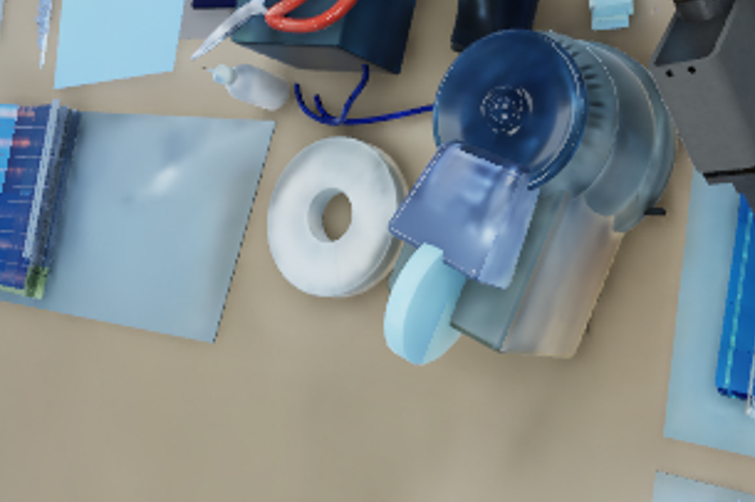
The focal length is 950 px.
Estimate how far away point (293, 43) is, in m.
0.881
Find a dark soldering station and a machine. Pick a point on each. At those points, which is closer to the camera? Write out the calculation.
Dark soldering station: pixel (379, 38), depth ≈ 90.6 cm
Machine: pixel (568, 152), depth ≈ 67.7 cm
Depths: 67.7 < 90.6
Closer to the camera: machine
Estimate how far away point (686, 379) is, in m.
0.750
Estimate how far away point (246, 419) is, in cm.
94.6
